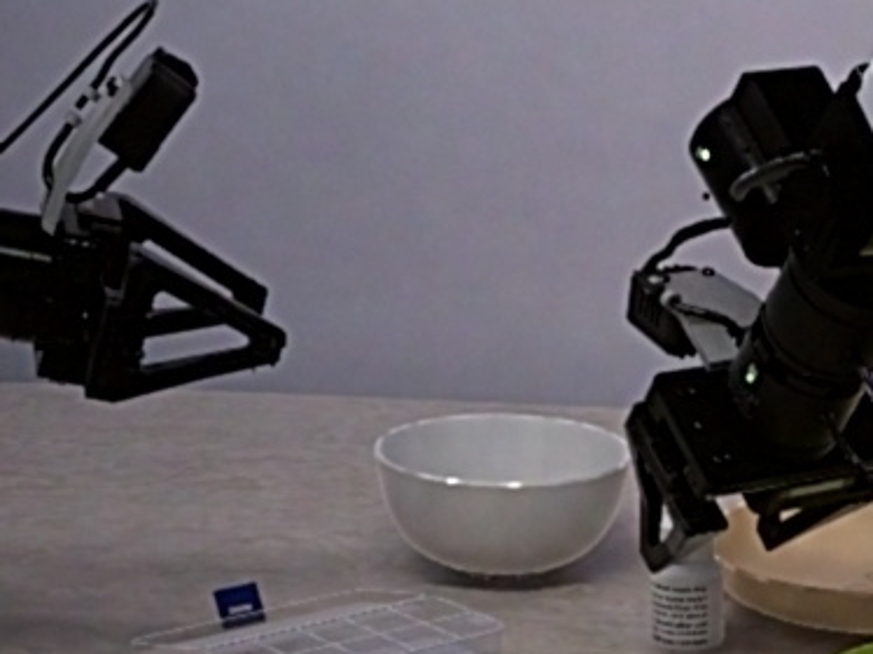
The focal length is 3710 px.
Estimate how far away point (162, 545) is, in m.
1.90
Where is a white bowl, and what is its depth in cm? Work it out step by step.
Position in the image: (561, 486)
Edges: (382, 496), (623, 496)
Span in the image = 623 − 382 = 241 px
Physical span ≈ 11.8 cm
Distance = focal length × physical span / span in the image = 3710 × 11.8 / 241 = 181.7 cm
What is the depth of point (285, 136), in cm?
223.7
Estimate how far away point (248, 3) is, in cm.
222.0
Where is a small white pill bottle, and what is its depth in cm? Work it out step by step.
Position in the image: (685, 624)
Edges: (687, 560), (687, 651)
Span in the image = 651 − 560 = 91 px
Physical span ≈ 4.3 cm
Distance = focal length × physical span / span in the image = 3710 × 4.3 / 91 = 175.3 cm
